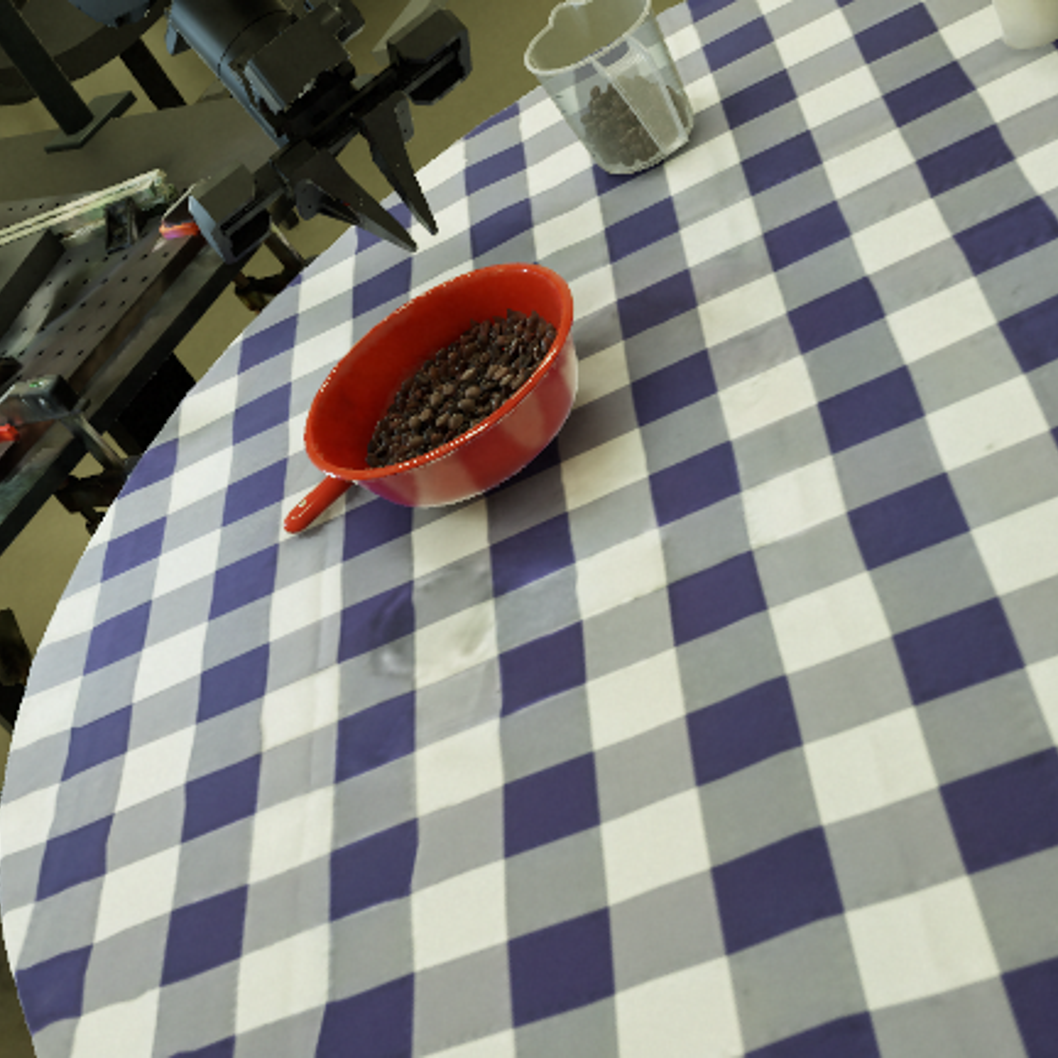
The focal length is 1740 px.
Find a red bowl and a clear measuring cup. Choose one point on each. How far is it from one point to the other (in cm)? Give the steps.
Red bowl: at (368, 397), depth ≈ 96.7 cm
Clear measuring cup: at (606, 67), depth ≈ 100.4 cm
Offset across the image ≈ 23.7 cm
Depth offset = 100.4 − 96.7 = 3.7 cm
Distance = √(offset across the image² + depth offset²) = √(23.7² + 3.7²) = 24.0 cm
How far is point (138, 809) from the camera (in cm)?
86.4
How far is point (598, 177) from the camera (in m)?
1.079
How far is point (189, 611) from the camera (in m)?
0.970
